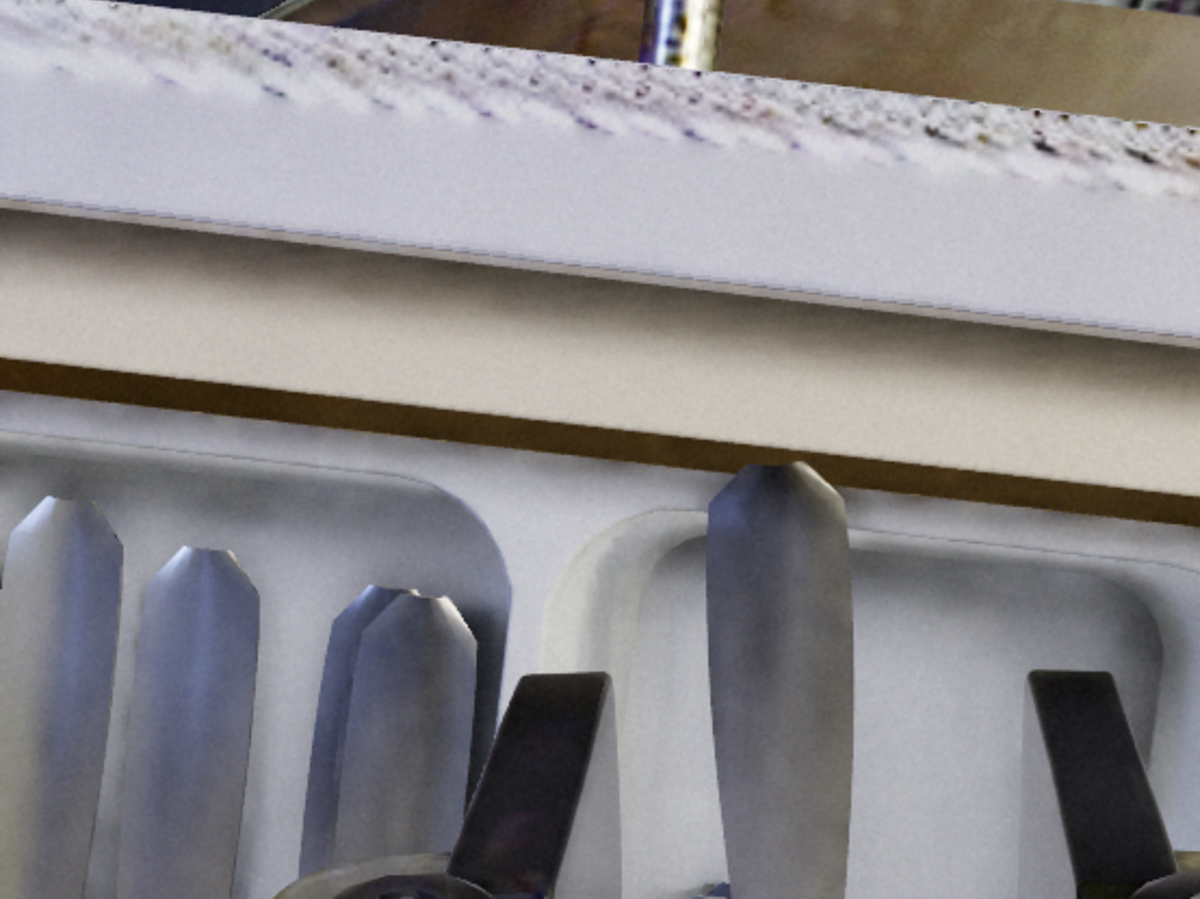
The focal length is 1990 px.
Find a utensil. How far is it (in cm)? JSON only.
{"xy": [178, 806], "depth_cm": 28.4}
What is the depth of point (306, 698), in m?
0.286
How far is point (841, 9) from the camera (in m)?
1.025
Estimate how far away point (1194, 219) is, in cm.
17.9
